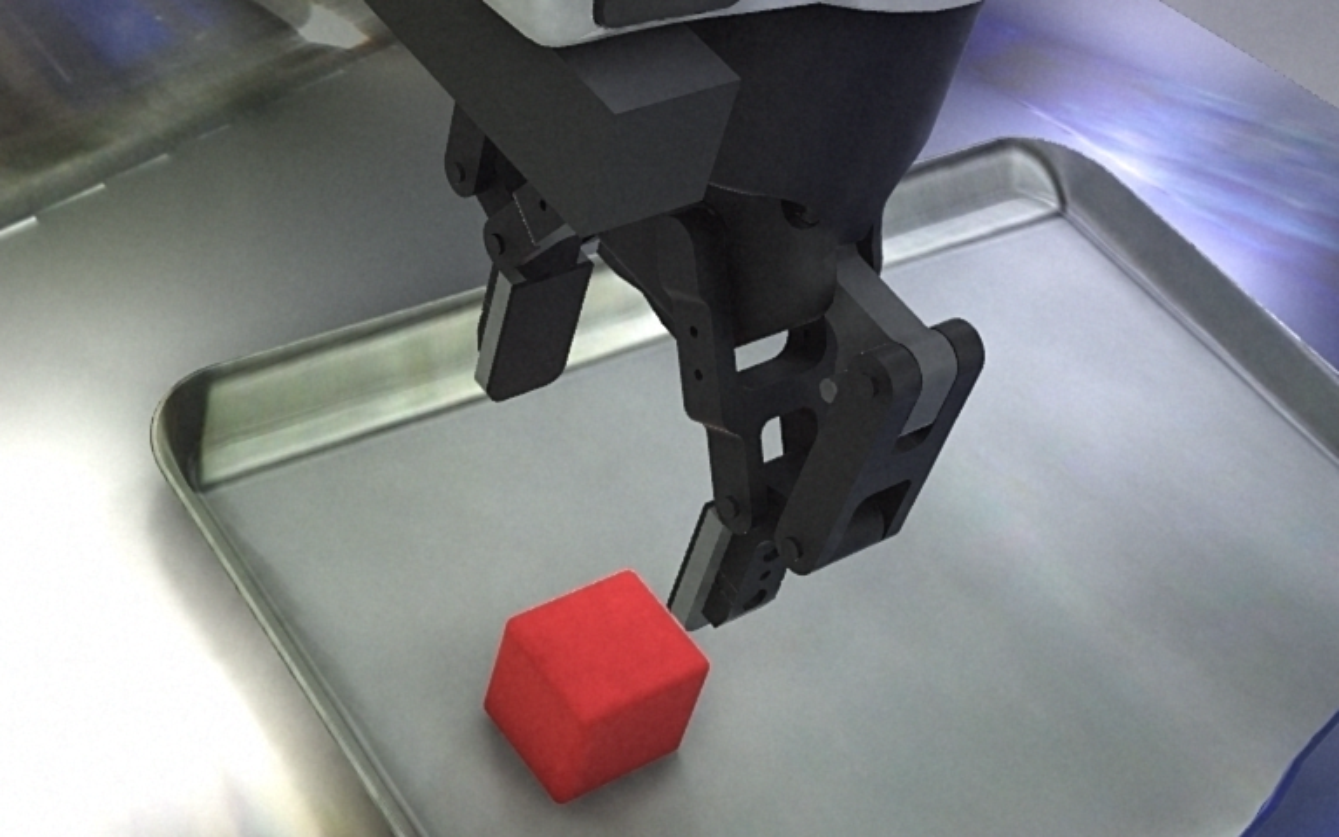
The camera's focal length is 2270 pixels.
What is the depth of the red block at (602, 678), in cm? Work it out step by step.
Real span ~ 5.4 cm
Edge pixels: (500, 730), (688, 636)
Apparent span = sqrt((688 - 500)**2 + (730 - 636)**2) = 210 px
Distance = focal length * real span / apparent span = 2270 * 5.4 / 210 = 58.4 cm
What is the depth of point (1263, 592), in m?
0.677
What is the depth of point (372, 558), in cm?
60.6
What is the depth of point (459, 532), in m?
0.620
